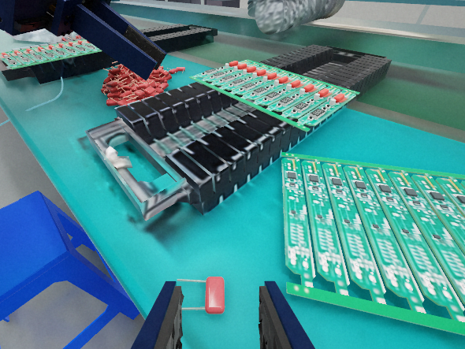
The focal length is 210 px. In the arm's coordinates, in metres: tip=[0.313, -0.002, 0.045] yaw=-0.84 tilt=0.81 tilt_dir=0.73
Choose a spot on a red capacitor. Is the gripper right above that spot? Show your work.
Red capacitor: at (216, 290)
Spot straight below the gripper: (219, 347)
Offset right in the image ≈ -0.001 m
Offset up in the image ≈ 0.021 m
Image right, in the arm's axes = (cos(yaw), sin(yaw)) = (cos(-0.84), sin(-0.84)) = (0.667, -0.745)
Image up, in the arm's axes = (-sin(yaw), cos(yaw)) = (0.745, 0.667)
Move = offset right · image right + offset up · image up = -0.001 · (0.667, -0.745) + 0.021 · (0.745, 0.667) = (0.015, 0.015) m
New position = tip + move = (0.313, -0.002) + (0.015, 0.015) = (0.328, 0.013) m
Distance to move = √(0.015² + 0.015²) = 0.021 m
Lined up (within 0.02 m)? 0.021 ≥ 0.02, so no
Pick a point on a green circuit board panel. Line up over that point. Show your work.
Green circuit board panel: at (318, 213)
Spot straight below the gripper: (219, 347)
Offset right in the image ≈ 0.069 m
Offset up in the image ≈ 0.067 m
Image right, in the arm's axes = (cos(yaw), sin(yaw)) = (cos(-0.84), sin(-0.84)) = (0.667, -0.745)
Image up, in the arm's axes = (-sin(yaw), cos(yaw)) = (0.745, 0.667)
Move = offset right · image right + offset up · image up = 0.069 · (0.667, -0.745) + 0.067 · (0.745, 0.667) = (0.096, -0.007) m
New position = tip + move = (0.313, -0.002) + (0.096, -0.007) = (0.409, -0.009) m
Distance to move = √(0.096² + (-0.007)²) = 0.096 m
Lined up before moving (within 0.02 m)? 0.096 ≥ 0.02, so no
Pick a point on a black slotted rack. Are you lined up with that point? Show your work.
Black slotted rack: at (196, 130)
Spot straight below the gripper: (219, 347)
Offset right in the image ≈ -0.021 m
Offset up in the image ≈ 0.164 m
Image right, in the arm's axes = (cos(yaw), sin(yaw)) = (cos(-0.84), sin(-0.84)) = (0.667, -0.745)
Image up, in the arm's axes = (-sin(yaw), cos(yaw)) = (0.745, 0.667)
Move = offset right · image right + offset up · image up = -0.021 · (0.667, -0.745) + 0.164 · (0.745, 0.667) = (0.108, 0.125) m
New position = tip + move = (0.313, -0.002) + (0.108, 0.125) = (0.421, 0.123) m
Distance to move = √(0.108² + 0.125²) = 0.165 m
Lined up (within 0.02 m)? 0.165 ≥ 0.02, so no
